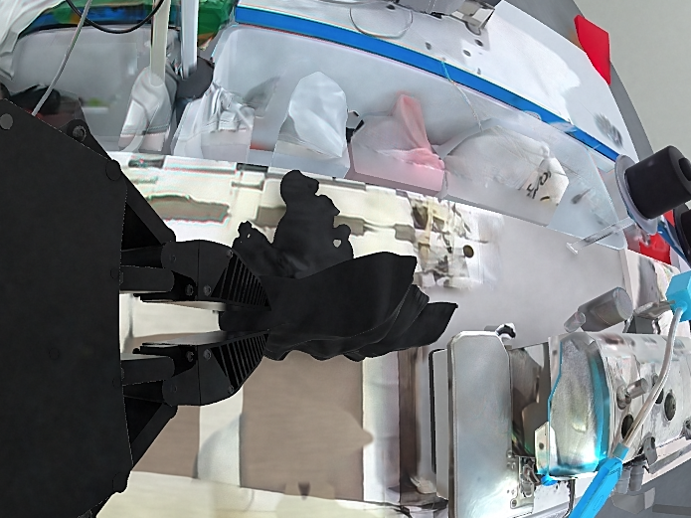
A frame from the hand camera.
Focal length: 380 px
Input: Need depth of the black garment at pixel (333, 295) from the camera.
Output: Approx. 19.7 cm
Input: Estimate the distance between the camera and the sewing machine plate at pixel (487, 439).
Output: Approx. 34.5 cm
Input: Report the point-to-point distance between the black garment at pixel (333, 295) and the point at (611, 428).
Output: Approx. 25.5 cm
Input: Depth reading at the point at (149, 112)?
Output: Approx. 52.8 cm
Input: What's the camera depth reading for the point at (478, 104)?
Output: Approx. 81.0 cm
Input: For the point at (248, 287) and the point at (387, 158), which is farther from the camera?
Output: The point at (387, 158)
